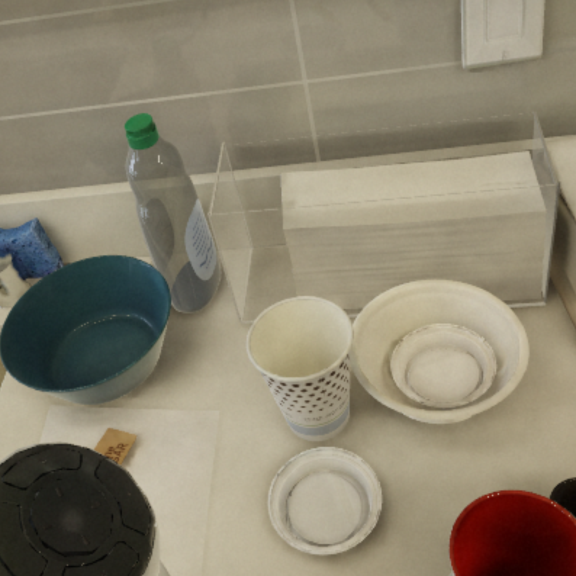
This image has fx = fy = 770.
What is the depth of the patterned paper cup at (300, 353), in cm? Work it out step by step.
True span ≈ 13.0 cm
Edges: (300, 295), (300, 437)
Span in the image = 437 − 295 = 142 px
Depth = focal length × true span / span in the image = 770 × 13.0 / 142 = 70.5 cm
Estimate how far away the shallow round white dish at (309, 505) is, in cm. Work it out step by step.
True span ≈ 9.4 cm
Edges: (285, 541), (364, 461)
Span in the image = √((364 − 285)² + (541 − 461)²) = 112 px
Depth = focal length × true span / span in the image = 770 × 9.4 / 112 = 64.6 cm
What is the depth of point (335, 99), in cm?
76.5
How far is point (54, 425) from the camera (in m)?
0.753
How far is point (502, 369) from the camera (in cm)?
69.1
